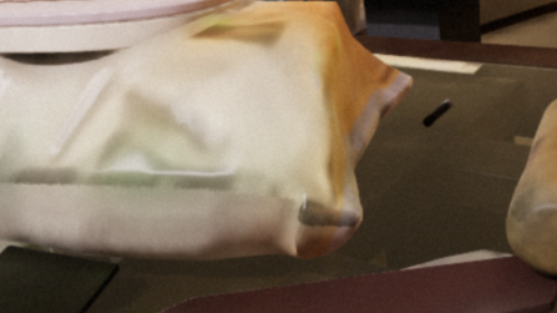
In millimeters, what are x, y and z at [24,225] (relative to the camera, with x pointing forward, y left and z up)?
(218, 70, -19)

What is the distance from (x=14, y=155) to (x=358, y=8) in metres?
0.548

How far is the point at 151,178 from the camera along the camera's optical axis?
189 mm

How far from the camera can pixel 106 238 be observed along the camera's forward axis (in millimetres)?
205

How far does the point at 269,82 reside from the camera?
0.621 feet

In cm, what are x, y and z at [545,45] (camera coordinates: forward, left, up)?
(62.6, -21.7, 9.0)

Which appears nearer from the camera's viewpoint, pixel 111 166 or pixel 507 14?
pixel 111 166

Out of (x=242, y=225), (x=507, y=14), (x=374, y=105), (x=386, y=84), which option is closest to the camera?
(x=242, y=225)

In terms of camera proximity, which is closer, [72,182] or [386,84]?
[72,182]

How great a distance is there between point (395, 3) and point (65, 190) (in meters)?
0.314

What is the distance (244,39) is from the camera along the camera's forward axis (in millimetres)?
200

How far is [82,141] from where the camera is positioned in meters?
0.201

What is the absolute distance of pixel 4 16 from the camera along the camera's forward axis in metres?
0.214

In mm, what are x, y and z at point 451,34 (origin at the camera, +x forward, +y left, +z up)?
(470, -105, 74)

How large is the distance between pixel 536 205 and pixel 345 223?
1.72 inches

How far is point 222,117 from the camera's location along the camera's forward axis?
0.619 ft

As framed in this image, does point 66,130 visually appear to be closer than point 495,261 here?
No

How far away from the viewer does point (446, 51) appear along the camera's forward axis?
34.3 cm

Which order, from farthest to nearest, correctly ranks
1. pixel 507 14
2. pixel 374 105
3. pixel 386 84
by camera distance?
pixel 507 14, pixel 386 84, pixel 374 105

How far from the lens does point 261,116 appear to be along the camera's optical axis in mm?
185

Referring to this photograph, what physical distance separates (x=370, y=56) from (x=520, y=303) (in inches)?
4.63

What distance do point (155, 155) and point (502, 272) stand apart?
87 millimetres

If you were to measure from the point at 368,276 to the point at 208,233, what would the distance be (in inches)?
1.59
